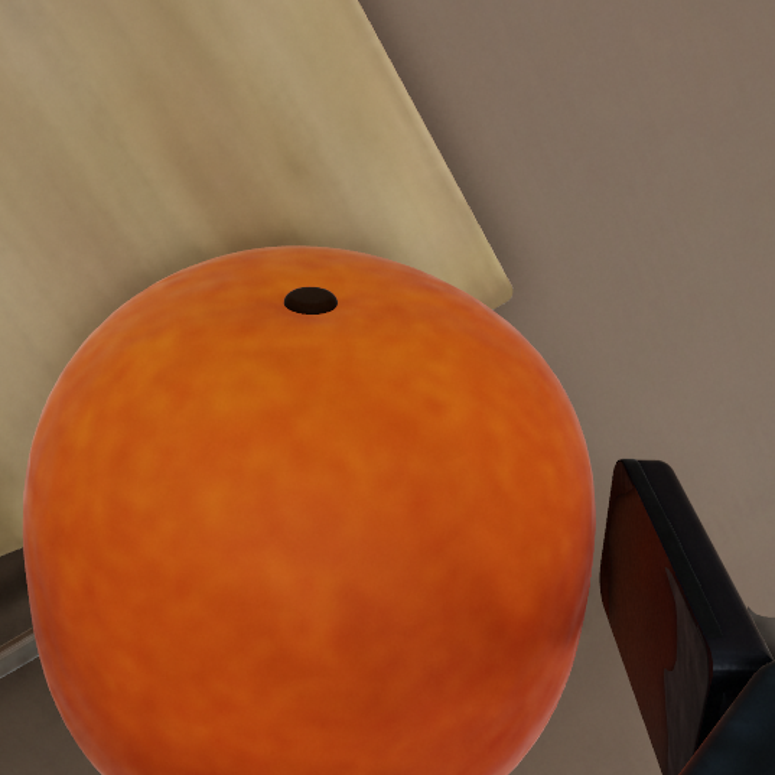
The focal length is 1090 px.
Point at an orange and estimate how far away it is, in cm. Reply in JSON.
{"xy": [329, 553], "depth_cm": 10.6}
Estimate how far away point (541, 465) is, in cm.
11.7
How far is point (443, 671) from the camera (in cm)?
11.1
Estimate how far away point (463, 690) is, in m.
0.11
